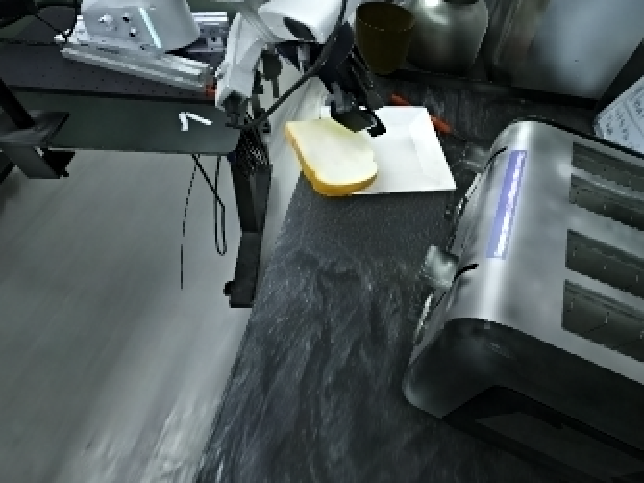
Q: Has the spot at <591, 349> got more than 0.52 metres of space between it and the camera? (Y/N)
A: N
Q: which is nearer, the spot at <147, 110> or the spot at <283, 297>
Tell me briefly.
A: The spot at <283, 297> is closer.
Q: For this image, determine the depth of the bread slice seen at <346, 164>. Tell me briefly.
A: Its depth is about 0.485 metres.
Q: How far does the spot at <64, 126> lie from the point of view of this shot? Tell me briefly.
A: It's roughly 0.738 metres from the lens.
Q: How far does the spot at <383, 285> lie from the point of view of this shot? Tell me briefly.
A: Approximately 0.439 metres.
